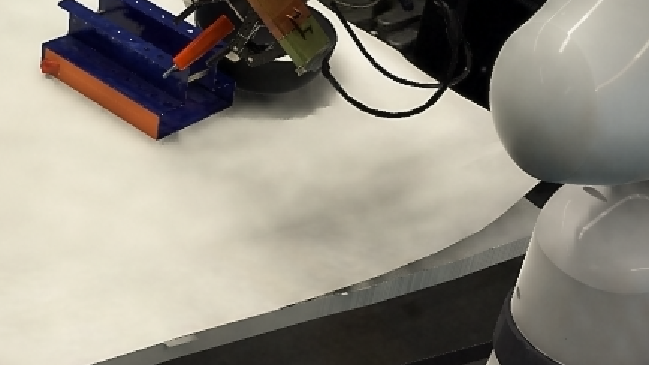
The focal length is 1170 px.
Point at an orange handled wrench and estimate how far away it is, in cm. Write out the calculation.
Position in the image: (199, 45)
Endpoints: (163, 77), (230, 21)
Size in the image = sqrt((230 - 163)**2 + (77 - 21)**2) = 87 px
Physical size ~ 9.2 cm
Distance from the camera = focal length * physical size / size in the image = 1170 * 9.2 / 87 = 123.7 cm
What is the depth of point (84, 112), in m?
1.279
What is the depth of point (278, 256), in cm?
112.1
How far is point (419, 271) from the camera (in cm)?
113.9
